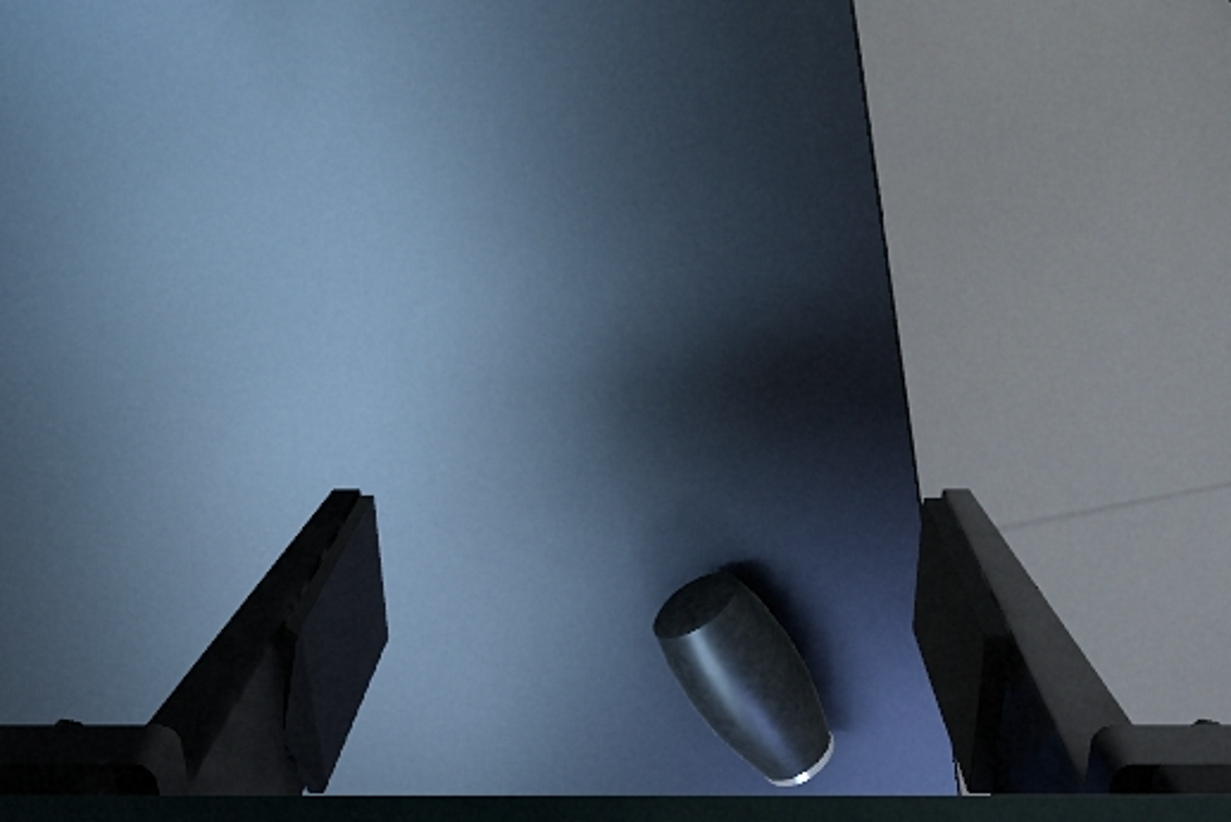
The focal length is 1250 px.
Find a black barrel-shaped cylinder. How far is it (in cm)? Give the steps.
Position in the image: (755, 687)
Edges: (679, 588), (816, 772)
Apparent size = √((816 - 679)² + (772 - 588)²) = 229 px
True size ≈ 5.2 cm
Depth = focal length × true size / apparent size = 1250 × 5.2 / 229 = 28.4 cm
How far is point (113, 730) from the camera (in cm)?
11.7
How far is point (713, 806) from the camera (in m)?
0.10
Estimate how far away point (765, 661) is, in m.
0.27
